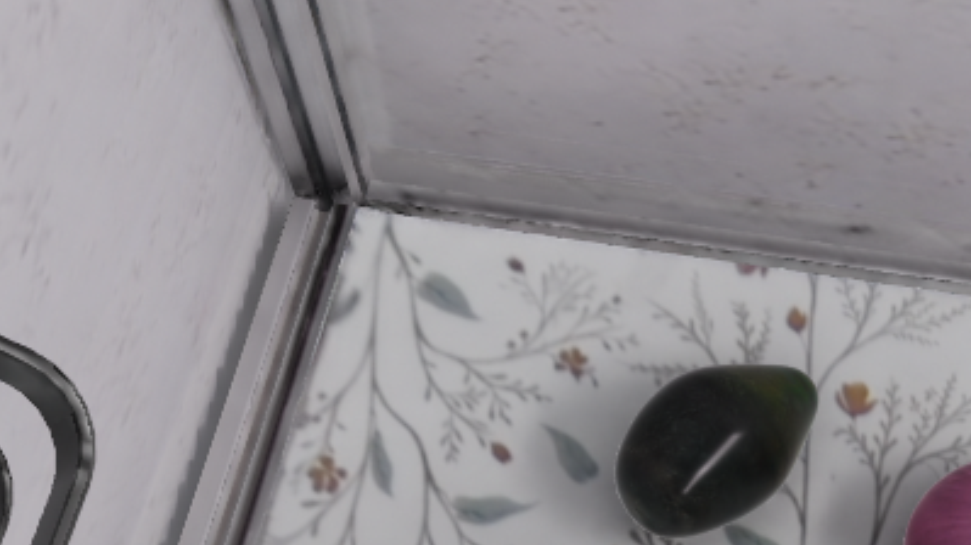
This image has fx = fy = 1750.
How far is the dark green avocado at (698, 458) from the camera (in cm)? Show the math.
Actual size ≈ 8.6 cm
Opposite edges: (635, 522), (790, 367)
Size in pixels = √((790 − 635)² + (522 − 367)²) = 219 px
Depth = focal length × actual size ÷ size in pixels = 1750 × 8.6 ÷ 219 = 68.7 cm
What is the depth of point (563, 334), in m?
0.723
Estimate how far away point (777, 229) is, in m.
0.814
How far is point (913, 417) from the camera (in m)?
0.687
